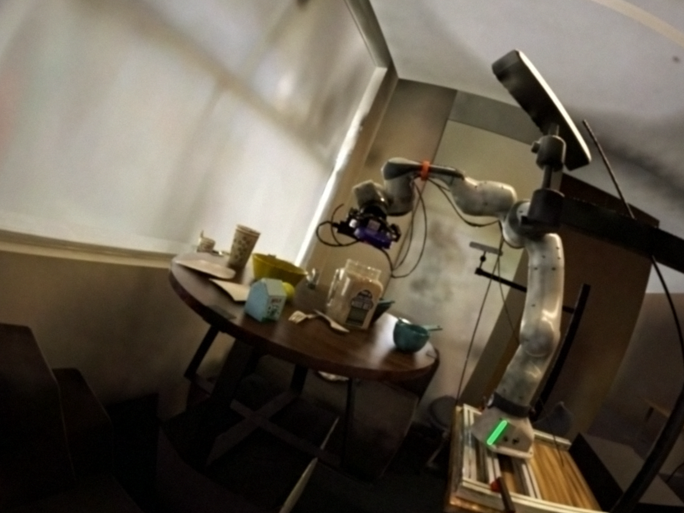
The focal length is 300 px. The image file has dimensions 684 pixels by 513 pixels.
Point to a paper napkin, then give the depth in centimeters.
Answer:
(207, 267), 72.8 centimeters

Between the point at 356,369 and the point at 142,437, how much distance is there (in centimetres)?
139.4

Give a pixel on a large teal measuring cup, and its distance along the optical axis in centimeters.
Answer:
(399,335), 66.6 centimeters

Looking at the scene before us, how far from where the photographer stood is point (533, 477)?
0.533 meters

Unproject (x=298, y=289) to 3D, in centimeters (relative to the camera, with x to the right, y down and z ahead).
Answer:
(-13.8, 10.3, 94.3)

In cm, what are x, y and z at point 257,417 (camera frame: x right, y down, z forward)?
(-27.6, 52.4, 86.5)

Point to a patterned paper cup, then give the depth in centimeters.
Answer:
[243, 233], 90.2 centimeters

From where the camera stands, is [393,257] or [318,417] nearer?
[318,417]

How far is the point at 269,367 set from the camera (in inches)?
66.98

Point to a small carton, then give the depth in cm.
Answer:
(264, 292), 52.5 cm

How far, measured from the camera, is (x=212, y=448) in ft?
2.102

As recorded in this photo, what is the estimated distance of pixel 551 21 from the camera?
1.101 meters

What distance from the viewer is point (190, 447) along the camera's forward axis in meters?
0.570

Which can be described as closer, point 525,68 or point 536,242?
point 525,68

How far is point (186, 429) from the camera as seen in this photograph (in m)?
0.677

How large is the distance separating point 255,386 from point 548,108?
1201 mm

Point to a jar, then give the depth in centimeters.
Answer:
(363, 292), 69.1 centimeters

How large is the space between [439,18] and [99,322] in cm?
261.3

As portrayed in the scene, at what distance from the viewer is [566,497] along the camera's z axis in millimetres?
481

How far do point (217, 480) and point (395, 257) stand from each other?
2.098 meters

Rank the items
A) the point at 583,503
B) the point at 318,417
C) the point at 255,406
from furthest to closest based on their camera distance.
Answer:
the point at 318,417 → the point at 255,406 → the point at 583,503

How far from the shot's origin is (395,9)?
1642 millimetres
